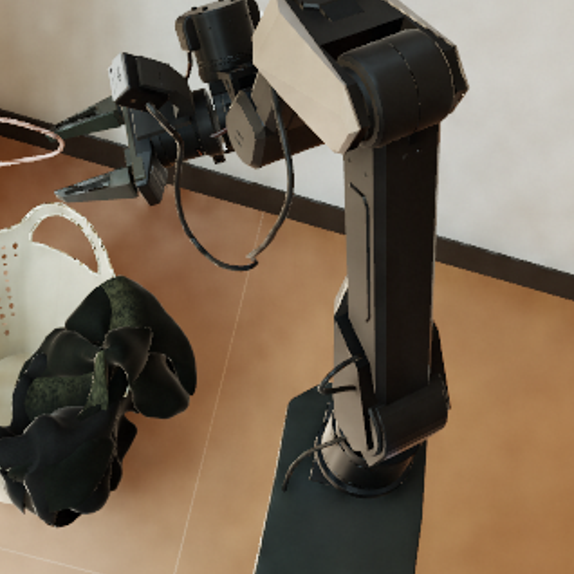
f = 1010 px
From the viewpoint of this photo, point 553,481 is 1.89 m away.
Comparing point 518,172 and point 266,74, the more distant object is point 518,172.
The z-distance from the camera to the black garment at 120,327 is 1.44 m.
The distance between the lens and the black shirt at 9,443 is 1.36 m.
